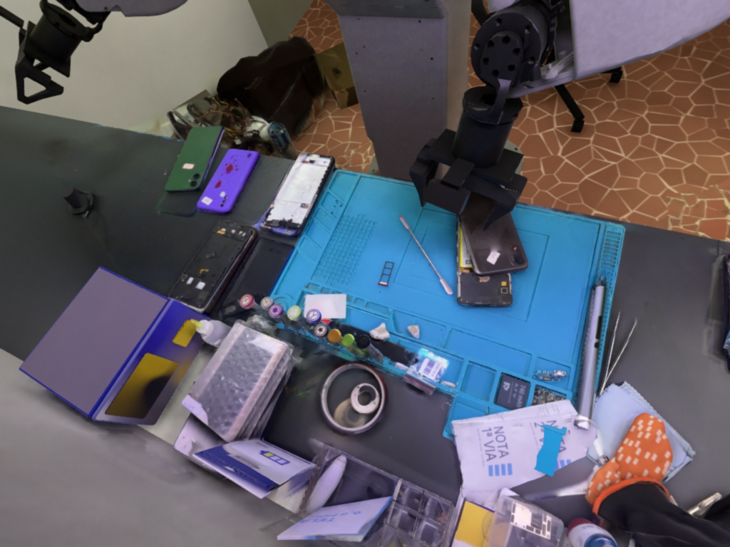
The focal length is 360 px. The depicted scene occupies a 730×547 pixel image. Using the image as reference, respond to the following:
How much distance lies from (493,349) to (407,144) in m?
0.50

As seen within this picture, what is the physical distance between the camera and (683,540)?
30.3 cm

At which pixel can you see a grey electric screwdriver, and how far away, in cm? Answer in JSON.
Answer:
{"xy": [595, 355], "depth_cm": 43.8}

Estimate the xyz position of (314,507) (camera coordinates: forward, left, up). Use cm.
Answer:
(43.2, 6.0, -27.8)

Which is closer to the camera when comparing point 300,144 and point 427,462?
point 427,462

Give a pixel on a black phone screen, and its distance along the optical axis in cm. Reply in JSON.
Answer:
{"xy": [266, 273], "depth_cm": 60.1}

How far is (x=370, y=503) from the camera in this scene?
15.92 inches

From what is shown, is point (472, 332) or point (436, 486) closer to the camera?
point (436, 486)

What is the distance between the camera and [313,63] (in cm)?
185.7

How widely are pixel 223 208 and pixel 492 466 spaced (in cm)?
59.2

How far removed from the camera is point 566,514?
39.4 centimetres

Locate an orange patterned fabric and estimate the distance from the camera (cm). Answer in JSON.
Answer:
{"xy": [646, 457], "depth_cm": 38.7}

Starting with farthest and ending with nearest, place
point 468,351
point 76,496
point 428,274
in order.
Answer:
point 428,274, point 468,351, point 76,496

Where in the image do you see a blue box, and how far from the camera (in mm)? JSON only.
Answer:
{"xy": [147, 352], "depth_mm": 470}

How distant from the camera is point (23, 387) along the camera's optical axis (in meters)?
0.48

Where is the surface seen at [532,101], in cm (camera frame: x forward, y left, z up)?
(169.2, -77.9, 79.9)

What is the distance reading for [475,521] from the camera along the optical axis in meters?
0.40

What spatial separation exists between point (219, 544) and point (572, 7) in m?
0.52

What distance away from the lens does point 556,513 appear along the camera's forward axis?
39.6cm

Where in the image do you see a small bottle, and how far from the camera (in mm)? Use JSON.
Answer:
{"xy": [582, 528], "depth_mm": 355}

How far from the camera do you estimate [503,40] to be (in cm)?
31.5

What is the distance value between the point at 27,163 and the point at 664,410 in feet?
4.30
